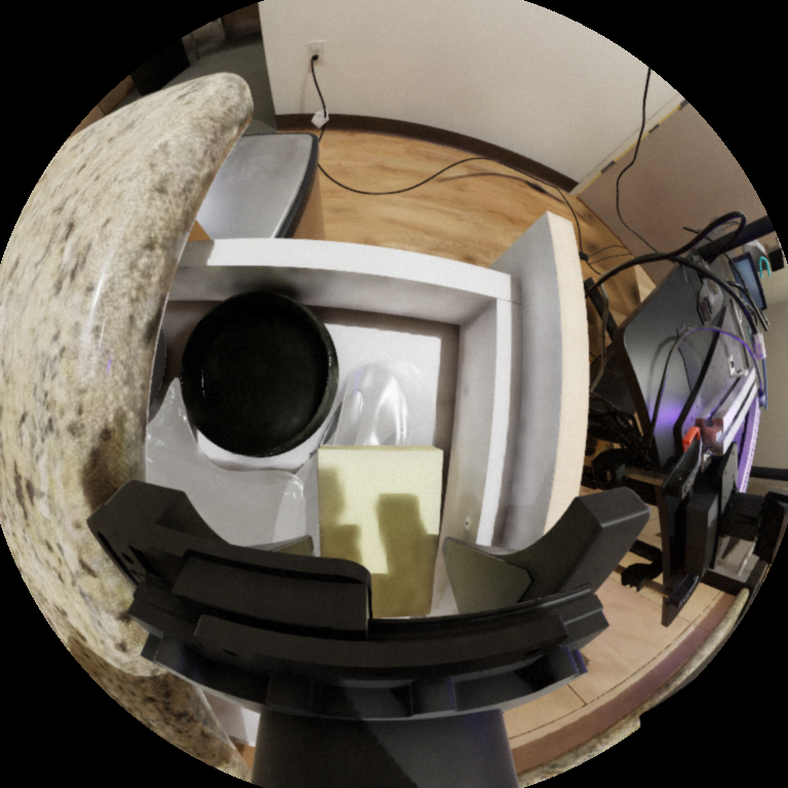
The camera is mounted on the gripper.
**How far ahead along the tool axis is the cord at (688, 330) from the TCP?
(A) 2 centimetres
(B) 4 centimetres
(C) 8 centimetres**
C

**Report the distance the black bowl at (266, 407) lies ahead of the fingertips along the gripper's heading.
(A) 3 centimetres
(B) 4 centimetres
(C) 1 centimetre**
B

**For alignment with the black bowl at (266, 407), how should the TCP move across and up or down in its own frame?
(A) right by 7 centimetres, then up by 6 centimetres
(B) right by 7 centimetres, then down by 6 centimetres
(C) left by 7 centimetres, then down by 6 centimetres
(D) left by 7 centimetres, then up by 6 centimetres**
D

